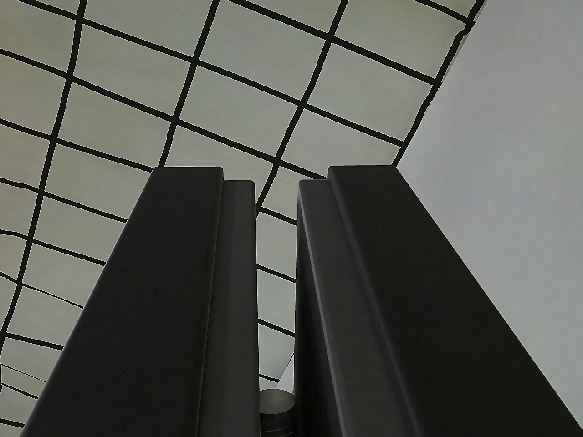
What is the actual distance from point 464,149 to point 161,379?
393 millimetres

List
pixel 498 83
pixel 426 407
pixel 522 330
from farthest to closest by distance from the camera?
1. pixel 498 83
2. pixel 522 330
3. pixel 426 407

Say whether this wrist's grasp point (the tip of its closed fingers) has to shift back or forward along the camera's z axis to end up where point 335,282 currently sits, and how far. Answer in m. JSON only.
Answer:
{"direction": "back", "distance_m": 0.024}

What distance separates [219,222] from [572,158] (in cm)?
27.9

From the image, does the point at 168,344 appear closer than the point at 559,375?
Yes

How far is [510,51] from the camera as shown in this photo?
392 millimetres

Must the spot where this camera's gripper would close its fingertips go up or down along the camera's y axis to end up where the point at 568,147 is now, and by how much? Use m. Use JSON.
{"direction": "up", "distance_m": 0.041}

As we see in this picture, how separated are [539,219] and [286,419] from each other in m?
0.268

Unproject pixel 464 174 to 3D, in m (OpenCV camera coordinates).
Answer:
(0.105, -0.027, 0.393)

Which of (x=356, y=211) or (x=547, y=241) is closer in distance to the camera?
(x=356, y=211)

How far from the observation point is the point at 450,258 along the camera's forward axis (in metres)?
0.045

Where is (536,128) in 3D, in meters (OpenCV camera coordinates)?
(0.126, -0.046, 0.334)

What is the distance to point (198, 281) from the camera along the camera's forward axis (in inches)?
1.65

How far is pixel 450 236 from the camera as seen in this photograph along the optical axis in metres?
0.384

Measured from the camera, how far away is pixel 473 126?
1.325 ft

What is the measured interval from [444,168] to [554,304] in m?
0.166

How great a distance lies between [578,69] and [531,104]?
0.113 feet

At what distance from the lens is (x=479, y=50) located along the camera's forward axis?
0.435 m

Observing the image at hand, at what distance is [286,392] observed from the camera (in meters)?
0.068

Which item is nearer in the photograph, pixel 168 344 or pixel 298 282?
pixel 168 344

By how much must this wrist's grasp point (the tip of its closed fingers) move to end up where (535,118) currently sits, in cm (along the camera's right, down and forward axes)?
(12.9, -6.0, 27.1)

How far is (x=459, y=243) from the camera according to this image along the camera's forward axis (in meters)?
0.370

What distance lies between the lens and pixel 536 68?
0.354 m

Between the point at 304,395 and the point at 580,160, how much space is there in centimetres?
26.9

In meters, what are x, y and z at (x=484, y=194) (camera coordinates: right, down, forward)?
(0.108, -0.014, 0.362)

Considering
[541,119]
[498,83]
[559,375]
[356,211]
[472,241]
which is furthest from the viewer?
[498,83]

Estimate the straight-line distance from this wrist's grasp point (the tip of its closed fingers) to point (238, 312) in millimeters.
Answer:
27
